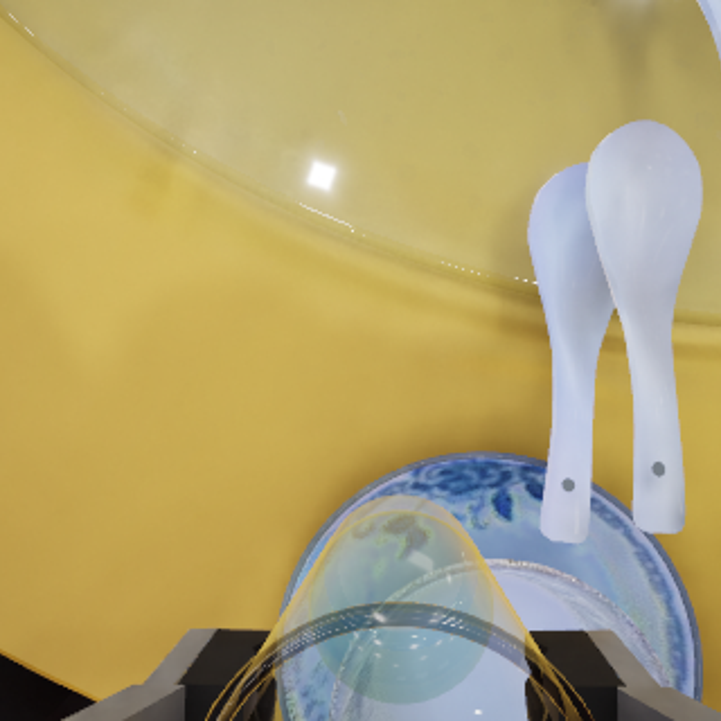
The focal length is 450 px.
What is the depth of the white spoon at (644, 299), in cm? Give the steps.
Real span ≈ 13.0 cm
Endpoints: (644, 119), (644, 531)
Span in the image = 531 - 119 = 412 px
Depth = focal length * real span / span in the image = 450 * 13.0 / 412 = 14.2 cm
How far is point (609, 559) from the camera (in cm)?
18.6
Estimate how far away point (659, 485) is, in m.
0.131
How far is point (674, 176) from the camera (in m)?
0.152
